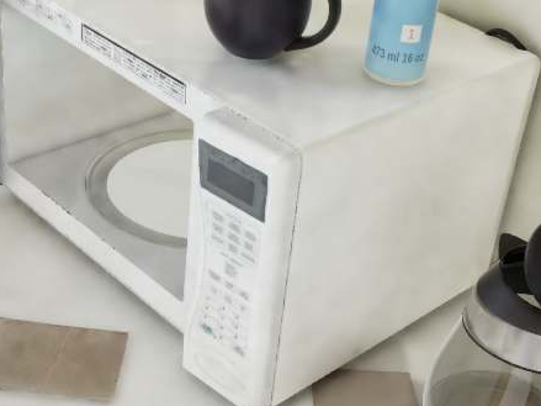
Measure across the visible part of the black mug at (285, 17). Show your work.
True size ~ 12.9 cm
Endpoints: (203, 1), (336, 27)
Size in pixels = sqrt((336 - 203)**2 + (27 - 1)**2) = 136 px
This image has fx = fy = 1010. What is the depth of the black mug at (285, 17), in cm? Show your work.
Distance = focal length * true size / size in pixels = 1010 * 12.9 / 136 = 95.8 cm
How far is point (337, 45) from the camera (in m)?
1.047
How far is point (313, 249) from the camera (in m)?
0.928
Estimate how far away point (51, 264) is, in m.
1.191
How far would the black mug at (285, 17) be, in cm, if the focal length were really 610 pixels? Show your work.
Distance = focal length * true size / size in pixels = 610 * 12.9 / 136 = 57.9 cm
